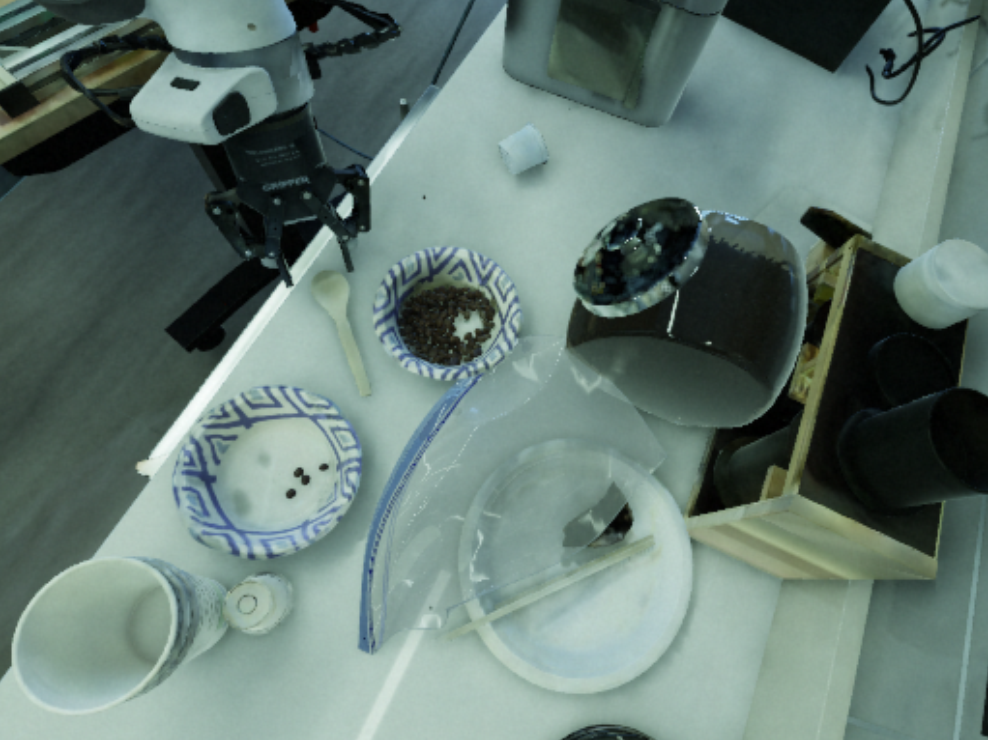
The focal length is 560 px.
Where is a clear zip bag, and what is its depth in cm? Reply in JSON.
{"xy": [445, 505], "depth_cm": 47.9}
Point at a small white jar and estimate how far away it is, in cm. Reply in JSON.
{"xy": [963, 275], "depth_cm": 44.5}
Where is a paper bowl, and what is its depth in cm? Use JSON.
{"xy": [227, 491], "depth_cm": 51.7}
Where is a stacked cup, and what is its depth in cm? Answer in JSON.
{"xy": [111, 630], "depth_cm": 41.7}
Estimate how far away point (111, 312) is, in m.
1.39
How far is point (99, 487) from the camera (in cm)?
125.7
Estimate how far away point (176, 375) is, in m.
1.37
